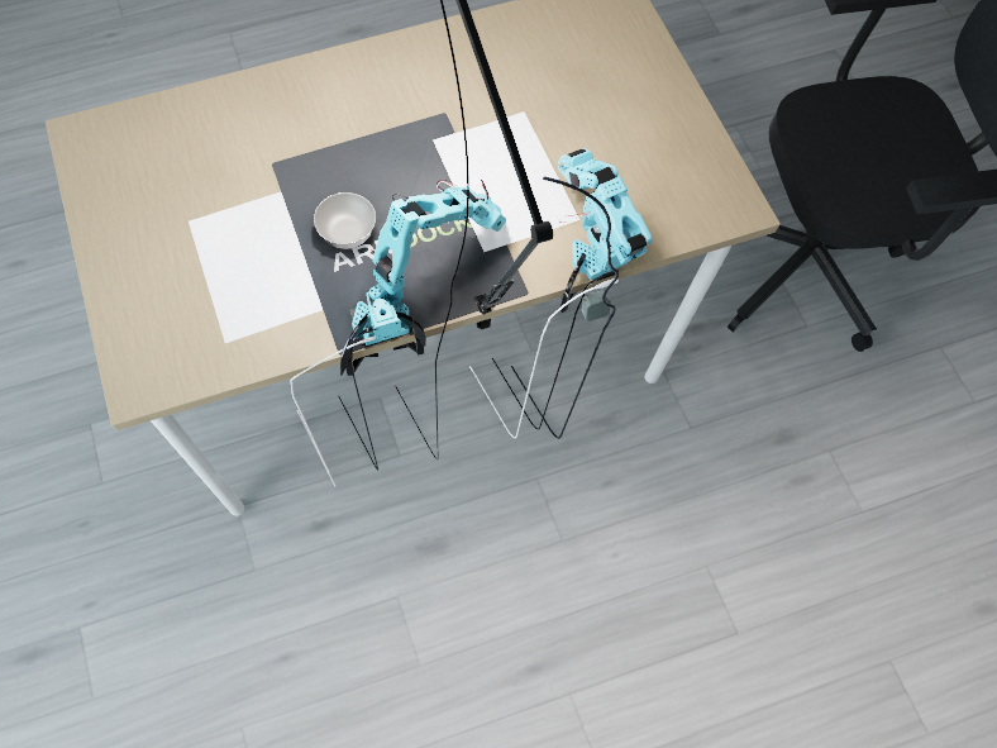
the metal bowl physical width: 0.11 meters
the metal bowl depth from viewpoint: 1.57 meters
